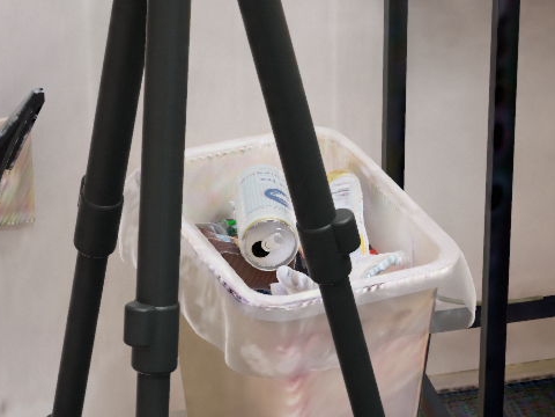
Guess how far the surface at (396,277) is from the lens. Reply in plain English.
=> The surface at (396,277) lies at roughly 261 cm from the camera.
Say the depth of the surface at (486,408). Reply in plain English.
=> The scene depth at the surface at (486,408) is 273 cm.
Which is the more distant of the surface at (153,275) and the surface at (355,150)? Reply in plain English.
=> Of the surface at (153,275) and the surface at (355,150), the one sitting further away is the surface at (355,150).
